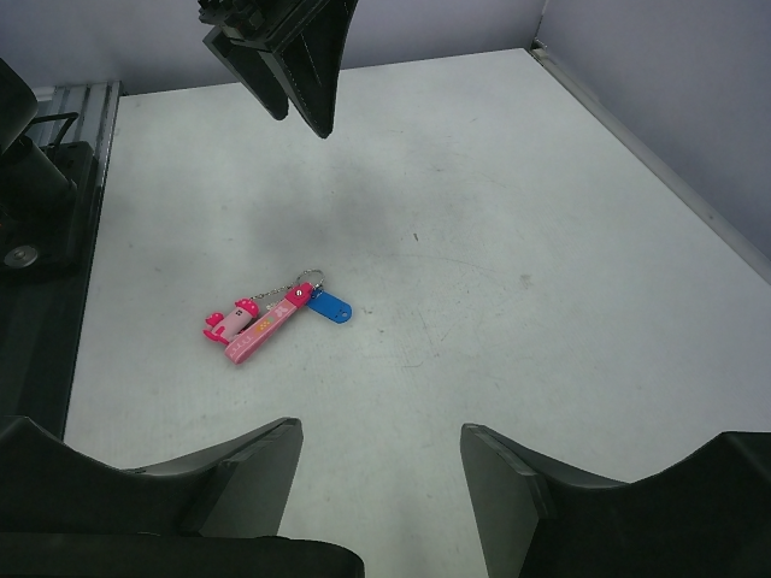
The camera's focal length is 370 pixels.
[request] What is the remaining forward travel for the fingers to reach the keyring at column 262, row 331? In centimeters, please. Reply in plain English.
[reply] The axial distance from the jaws to the keyring at column 262, row 331 is 16.8 cm.
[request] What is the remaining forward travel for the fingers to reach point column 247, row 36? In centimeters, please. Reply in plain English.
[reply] The axial distance from the jaws to point column 247, row 36 is 18.9 cm.
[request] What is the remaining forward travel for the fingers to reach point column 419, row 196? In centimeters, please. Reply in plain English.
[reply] The axial distance from the jaws to point column 419, row 196 is 36.0 cm.
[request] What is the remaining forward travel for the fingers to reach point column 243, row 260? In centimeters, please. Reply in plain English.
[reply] The axial distance from the jaws to point column 243, row 260 is 25.6 cm.
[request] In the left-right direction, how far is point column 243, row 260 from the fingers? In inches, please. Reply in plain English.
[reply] The sideways correction needed to align the end effector with point column 243, row 260 is 6.2 in left.
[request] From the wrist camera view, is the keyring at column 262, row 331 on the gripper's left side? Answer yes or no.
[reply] Yes.
